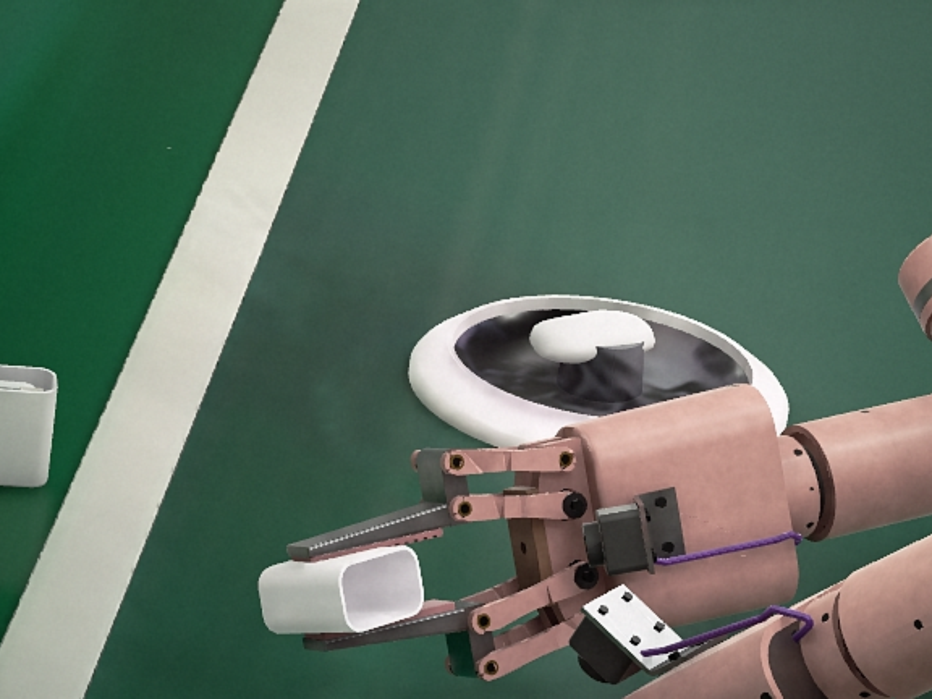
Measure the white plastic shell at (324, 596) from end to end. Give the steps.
True size: about 6.2 cm
Opposite edges: (262, 605), (422, 582)
Size in the image = sqrt((422 - 262)^2 + (605 - 582)^2) = 162 px
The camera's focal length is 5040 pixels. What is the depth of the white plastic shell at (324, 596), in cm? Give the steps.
Distance = focal length * true size / size in the image = 5040 * 6.2 / 162 = 192.9 cm
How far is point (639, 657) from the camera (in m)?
1.78
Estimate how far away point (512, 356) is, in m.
2.35
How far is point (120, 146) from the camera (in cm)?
256.6
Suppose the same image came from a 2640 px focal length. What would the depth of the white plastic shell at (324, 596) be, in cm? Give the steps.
Distance = focal length * true size / size in the image = 2640 * 6.2 / 162 = 101.0 cm
